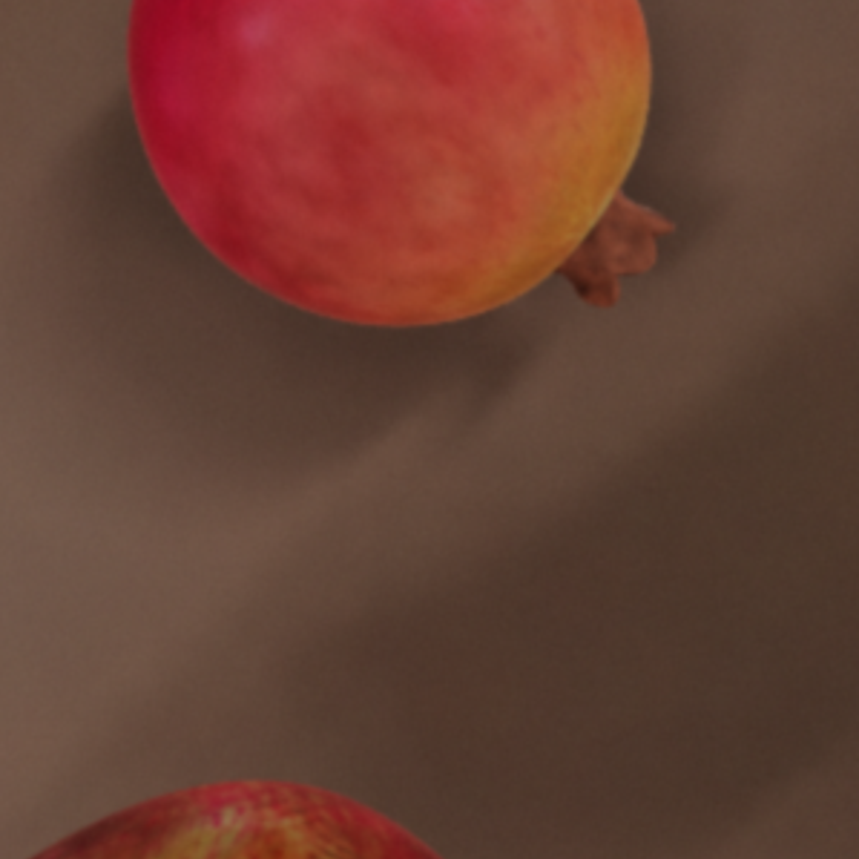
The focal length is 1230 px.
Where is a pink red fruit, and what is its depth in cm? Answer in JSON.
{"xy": [357, 53], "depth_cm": 15.5}
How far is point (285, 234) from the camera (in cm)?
16.8
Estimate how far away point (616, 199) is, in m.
0.188
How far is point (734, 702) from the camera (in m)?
0.233
